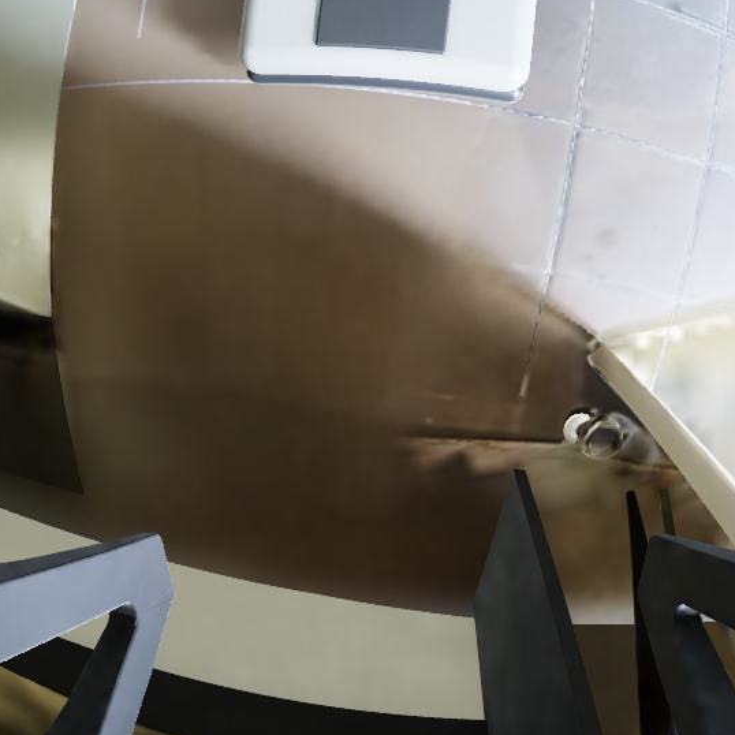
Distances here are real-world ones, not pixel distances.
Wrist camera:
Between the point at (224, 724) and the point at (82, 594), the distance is 1115 mm.
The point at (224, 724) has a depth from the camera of 892 mm.
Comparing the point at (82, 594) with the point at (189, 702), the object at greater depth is the point at (189, 702).
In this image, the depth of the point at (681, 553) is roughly 70 mm.
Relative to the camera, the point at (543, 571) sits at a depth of 845 mm.
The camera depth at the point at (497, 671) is 969 mm.
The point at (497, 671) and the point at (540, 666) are 268 mm apart.
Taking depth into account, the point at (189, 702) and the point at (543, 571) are 782 mm apart.
